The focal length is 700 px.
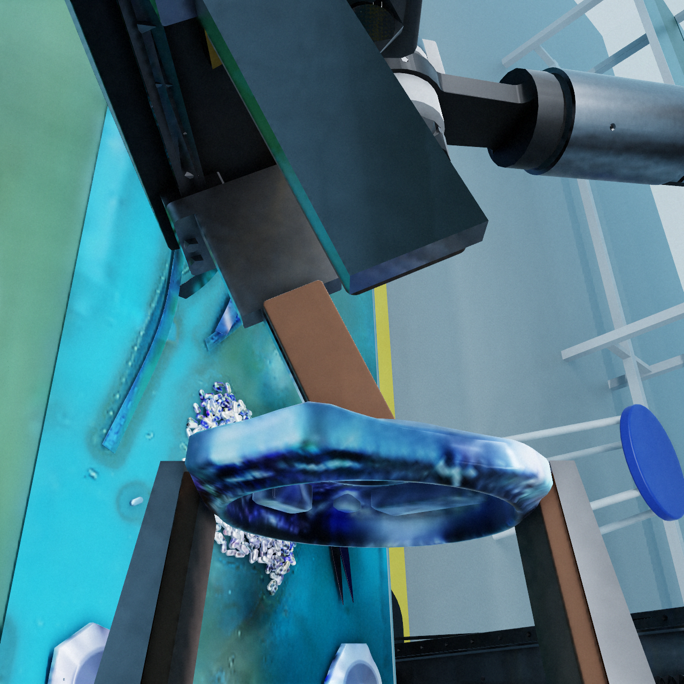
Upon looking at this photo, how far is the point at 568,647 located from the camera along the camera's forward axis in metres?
0.087

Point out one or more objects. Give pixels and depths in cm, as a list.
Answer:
- long thin strip (168,316): 45.8 cm
- black tweezers (344,557): 47.9 cm

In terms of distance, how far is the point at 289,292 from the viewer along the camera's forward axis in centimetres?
16.3

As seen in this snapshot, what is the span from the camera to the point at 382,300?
6.705 ft

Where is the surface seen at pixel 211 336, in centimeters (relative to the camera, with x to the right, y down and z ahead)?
(-8.9, -0.3, 47.7)

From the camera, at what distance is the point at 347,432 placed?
0.266 ft

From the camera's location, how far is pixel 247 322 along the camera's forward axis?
0.548ft

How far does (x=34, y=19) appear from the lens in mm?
476

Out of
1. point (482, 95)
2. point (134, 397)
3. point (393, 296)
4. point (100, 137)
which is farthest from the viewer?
point (393, 296)

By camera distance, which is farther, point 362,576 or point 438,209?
point 362,576

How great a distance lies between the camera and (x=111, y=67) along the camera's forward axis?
14.8 cm

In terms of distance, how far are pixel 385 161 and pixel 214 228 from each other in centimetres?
10.5

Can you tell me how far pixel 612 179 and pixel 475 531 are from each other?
55.8 centimetres

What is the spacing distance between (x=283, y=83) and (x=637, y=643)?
79mm

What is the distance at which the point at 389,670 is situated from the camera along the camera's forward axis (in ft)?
1.594

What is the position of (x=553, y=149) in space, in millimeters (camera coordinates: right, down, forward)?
(170, -155, 559)

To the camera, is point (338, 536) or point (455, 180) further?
point (338, 536)

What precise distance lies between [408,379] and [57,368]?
1641mm
